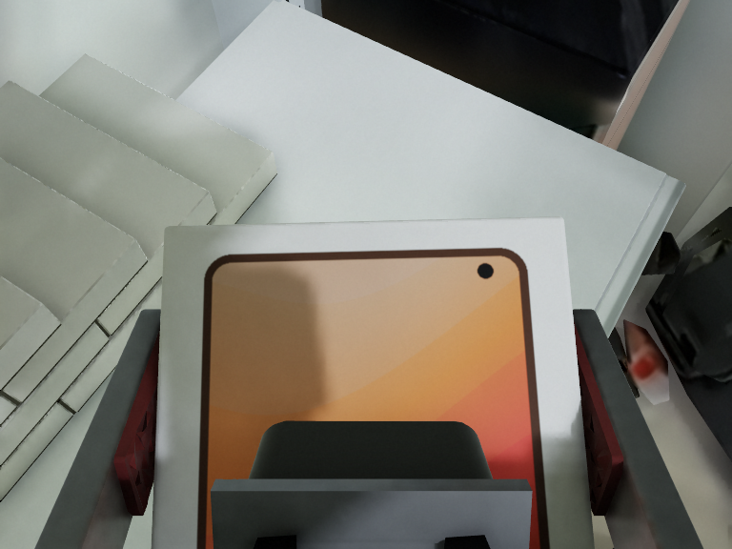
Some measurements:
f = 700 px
**Question:** Could you estimate how far pixel (424, 283) is from the camera? (Unit: centimetres) Tell me briefly.
**Answer:** Its depth is about 13.9cm.

**Question:** Tell me whether pixel (177, 233) is closer to the camera than pixel (105, 113). Return a boolean.
**Answer:** True

**Question:** Depth ordering question: pixel (135, 182) in front of pixel (513, 412) relative to the camera? Return a boolean.
**Answer:** False

**Question:** What distance is pixel (498, 337) from the camera at? (Unit: centimetres) Tell me briefly.
**Answer:** Its depth is about 13.7cm.

**Question:** How much distance separates the camera from pixel (473, 369)? (Unit: centimetres) Tell me briefly.
**Answer:** 13.5cm from the camera.

**Question:** What's the 3D distance pixel (473, 369) to pixel (498, 337)? (Unit: centimetres) Tell me briefly.
**Answer:** About 0.8cm, straight-line.

